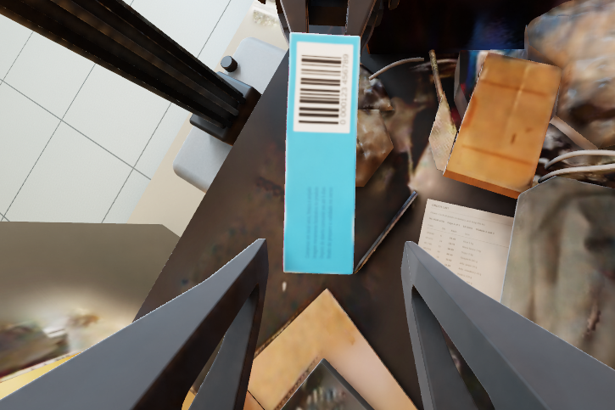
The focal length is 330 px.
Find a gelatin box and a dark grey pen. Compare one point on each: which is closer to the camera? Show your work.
Gelatin box: at (330, 112), depth ≈ 11.9 cm
Dark grey pen: at (367, 256), depth ≈ 49.2 cm
Compare the depths: 11.9 < 49.2
Closer: gelatin box
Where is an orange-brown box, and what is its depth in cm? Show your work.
Position in the image: (503, 138)
Edge pixels: (473, 185), (509, 56)
Apparent span = √((509 − 473)² + (185 − 56)²) = 134 px
Actual span ≈ 16.8 cm
Depth = focal length × actual span ÷ apparent span = 330 × 16.8 ÷ 134 = 41.4 cm
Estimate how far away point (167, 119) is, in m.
1.229
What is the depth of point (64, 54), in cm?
143.0
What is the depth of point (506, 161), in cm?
39.1
